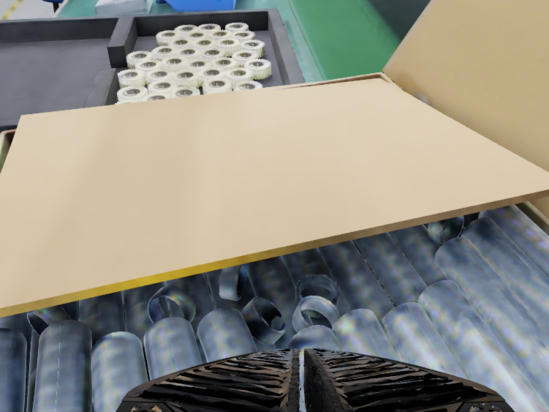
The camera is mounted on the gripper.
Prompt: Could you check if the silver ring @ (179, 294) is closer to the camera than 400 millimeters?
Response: Yes

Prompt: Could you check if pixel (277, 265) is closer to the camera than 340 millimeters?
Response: Yes

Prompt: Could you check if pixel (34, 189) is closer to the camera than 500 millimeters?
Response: Yes

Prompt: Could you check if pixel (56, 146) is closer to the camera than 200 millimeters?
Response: No

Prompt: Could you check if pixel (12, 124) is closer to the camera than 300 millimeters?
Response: No

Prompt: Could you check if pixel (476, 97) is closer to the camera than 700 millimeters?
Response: Yes

